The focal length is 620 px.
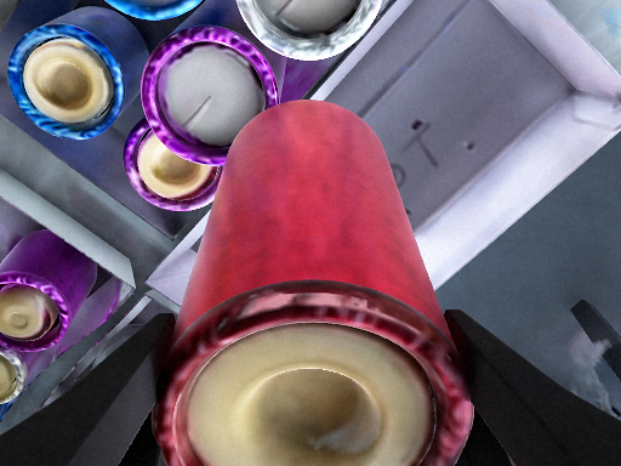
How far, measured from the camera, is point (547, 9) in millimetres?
281

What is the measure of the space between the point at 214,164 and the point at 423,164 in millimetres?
155

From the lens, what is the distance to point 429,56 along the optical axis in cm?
32.3

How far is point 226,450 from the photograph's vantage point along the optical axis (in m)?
0.104

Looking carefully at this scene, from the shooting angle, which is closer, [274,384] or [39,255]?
[274,384]

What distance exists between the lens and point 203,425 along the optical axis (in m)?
0.101

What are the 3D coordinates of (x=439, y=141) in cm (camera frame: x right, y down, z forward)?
(7.2, -5.1, 34.5)

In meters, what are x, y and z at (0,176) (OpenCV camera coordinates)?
(-0.174, -0.032, 0.345)

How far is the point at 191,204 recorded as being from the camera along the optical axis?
29.8cm

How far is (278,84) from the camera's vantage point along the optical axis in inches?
9.02

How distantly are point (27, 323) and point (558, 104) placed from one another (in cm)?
31.1

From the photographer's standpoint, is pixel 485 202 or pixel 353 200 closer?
pixel 353 200

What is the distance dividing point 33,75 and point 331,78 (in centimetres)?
13.6

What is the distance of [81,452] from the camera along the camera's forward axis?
0.068 metres

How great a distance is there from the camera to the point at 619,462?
0.063 meters

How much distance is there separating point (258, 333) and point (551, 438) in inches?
1.69

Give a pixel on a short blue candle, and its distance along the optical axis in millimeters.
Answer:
[61,72], 279 millimeters

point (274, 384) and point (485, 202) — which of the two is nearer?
point (274, 384)
